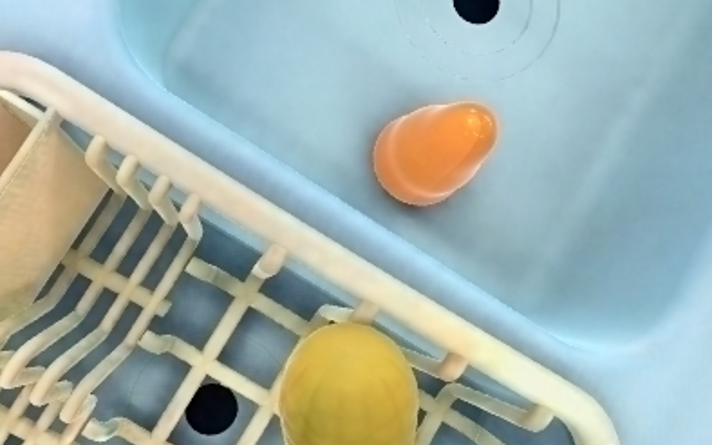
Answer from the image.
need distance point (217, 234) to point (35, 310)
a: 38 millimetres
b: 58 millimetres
b
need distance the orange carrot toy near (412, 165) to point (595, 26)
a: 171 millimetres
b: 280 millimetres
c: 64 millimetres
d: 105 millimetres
d
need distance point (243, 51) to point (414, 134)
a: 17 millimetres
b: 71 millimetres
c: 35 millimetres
b
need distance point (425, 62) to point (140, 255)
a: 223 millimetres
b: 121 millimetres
b
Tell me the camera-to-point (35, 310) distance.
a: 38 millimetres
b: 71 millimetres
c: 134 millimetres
c
